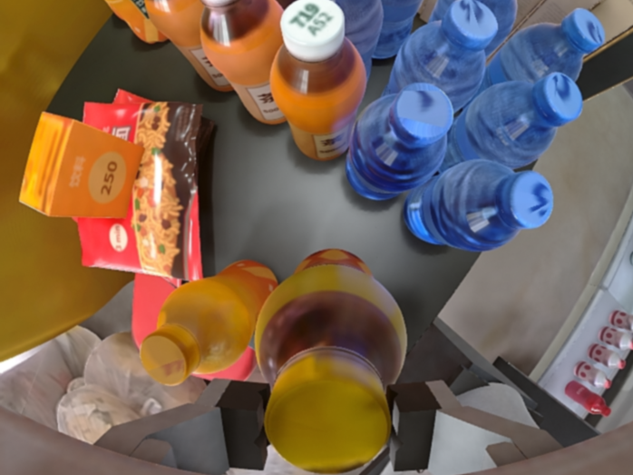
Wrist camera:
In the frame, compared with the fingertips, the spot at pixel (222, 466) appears lower.
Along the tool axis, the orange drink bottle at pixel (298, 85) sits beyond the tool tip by 9.9 cm.
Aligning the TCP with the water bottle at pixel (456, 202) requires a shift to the right.
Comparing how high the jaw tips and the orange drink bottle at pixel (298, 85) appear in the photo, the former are lower.
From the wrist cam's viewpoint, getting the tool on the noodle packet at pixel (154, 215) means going up.
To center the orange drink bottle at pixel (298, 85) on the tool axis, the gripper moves 1.8 cm left and 12.6 cm up.
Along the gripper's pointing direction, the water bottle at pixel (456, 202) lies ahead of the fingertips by 12.5 cm.
